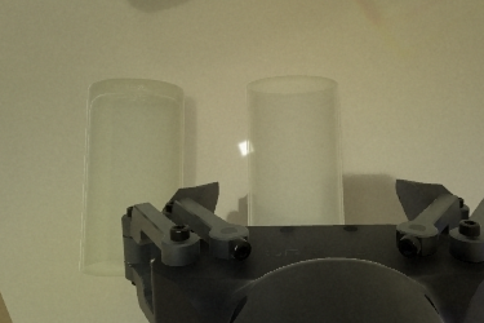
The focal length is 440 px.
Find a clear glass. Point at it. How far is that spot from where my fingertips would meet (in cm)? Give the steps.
Where the fingertips would meet: at (305, 182), depth: about 23.4 cm
Clear glass: at (311, 167), depth: about 26.3 cm
Ahead = object depth - fingertip depth = 26.3 - 23.4 = 2.9 cm
Right of the fingertips: about 0.5 cm
Down from the fingertips: about -0.5 cm
Straight-line distance = sqrt(ahead^2 + right^2 + down^2) = sqrt(2.9^2 + 0.5^2 + (-0.5)^2) = 3.0 cm
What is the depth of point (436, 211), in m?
0.135
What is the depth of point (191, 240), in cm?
11.6
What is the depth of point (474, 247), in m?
0.113
